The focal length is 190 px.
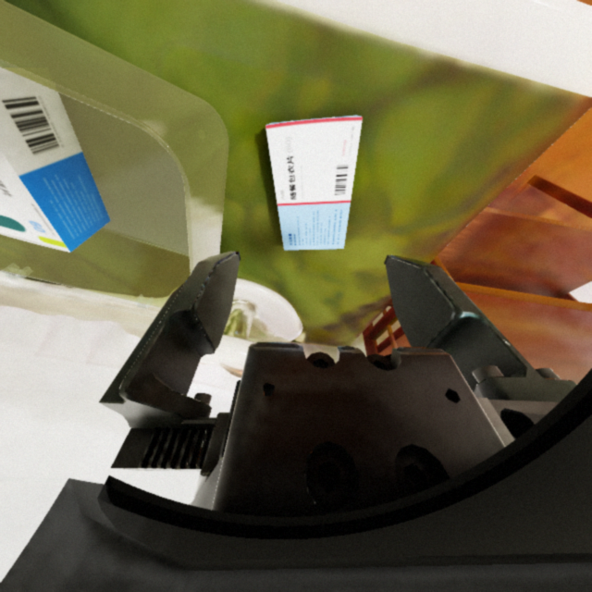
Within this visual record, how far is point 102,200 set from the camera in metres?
0.21

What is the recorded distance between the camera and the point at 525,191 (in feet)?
2.77

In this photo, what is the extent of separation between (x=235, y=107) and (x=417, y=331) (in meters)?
0.20

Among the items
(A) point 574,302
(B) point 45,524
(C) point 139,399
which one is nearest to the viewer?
(B) point 45,524

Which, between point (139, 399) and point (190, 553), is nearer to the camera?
point (190, 553)

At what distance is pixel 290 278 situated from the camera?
0.29 metres

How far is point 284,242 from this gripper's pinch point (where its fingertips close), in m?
0.11

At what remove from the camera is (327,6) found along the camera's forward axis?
0.11 metres

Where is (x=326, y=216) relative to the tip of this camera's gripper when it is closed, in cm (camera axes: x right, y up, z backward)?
(2.0, 5.5, -7.8)

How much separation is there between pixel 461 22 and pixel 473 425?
8.46 inches

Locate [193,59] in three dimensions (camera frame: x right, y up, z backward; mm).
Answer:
(-70, 162, -131)

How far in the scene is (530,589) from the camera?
11 millimetres

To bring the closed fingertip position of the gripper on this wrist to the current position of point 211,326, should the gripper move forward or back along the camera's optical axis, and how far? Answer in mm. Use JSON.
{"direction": "back", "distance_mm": 35}

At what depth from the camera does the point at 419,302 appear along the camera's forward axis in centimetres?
7.8

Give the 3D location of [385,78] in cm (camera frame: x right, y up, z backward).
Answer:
(6.2, 15.0, -13.2)

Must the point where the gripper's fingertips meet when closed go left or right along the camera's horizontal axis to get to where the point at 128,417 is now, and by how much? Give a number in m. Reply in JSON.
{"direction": "left", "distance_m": 0.058}

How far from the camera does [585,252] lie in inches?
21.06

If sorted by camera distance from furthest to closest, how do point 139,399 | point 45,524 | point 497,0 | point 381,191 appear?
point 381,191
point 497,0
point 139,399
point 45,524

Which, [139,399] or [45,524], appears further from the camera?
[139,399]

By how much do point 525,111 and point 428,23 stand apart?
0.316 feet

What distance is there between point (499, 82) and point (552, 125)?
0.197 ft

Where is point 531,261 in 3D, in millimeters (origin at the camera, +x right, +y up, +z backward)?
(700, 103, -568)

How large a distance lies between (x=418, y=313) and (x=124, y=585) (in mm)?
91

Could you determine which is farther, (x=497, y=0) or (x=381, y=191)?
(x=381, y=191)

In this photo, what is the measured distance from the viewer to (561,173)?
786mm

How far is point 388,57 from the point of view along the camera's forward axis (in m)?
0.12

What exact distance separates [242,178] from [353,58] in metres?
0.12
